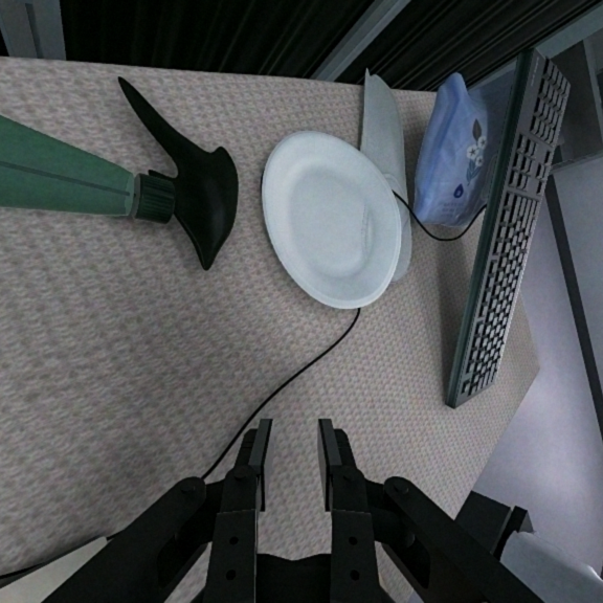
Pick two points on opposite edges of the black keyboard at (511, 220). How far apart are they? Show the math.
True span ~ 42.6 cm
Edges: (474, 396), (547, 55)
Span in pixels = sqrt((547 - 474)**2 + (396 - 55)**2) = 349 px
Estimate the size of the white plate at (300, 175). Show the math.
True span ~ 17.9 cm
Edges: (331, 135), (331, 306)
Span in pixels = 306 - 135 = 171 px
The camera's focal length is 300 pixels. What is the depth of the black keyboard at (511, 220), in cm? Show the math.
Distance from the camera = focal length * true span / span in pixels = 300 * 42.6 / 349 = 36.6 cm
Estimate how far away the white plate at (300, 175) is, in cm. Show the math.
Distance from the camera = focal length * true span / span in pixels = 300 * 17.9 / 171 = 31.4 cm
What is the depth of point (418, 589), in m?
0.095
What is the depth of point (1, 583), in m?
0.167
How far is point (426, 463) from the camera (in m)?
0.391
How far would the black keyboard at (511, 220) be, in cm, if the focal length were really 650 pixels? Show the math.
Distance from the camera = focal length * true span / span in pixels = 650 * 42.6 / 349 = 79.3 cm
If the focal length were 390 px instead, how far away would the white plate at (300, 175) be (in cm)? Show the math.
Distance from the camera = focal length * true span / span in pixels = 390 * 17.9 / 171 = 40.8 cm
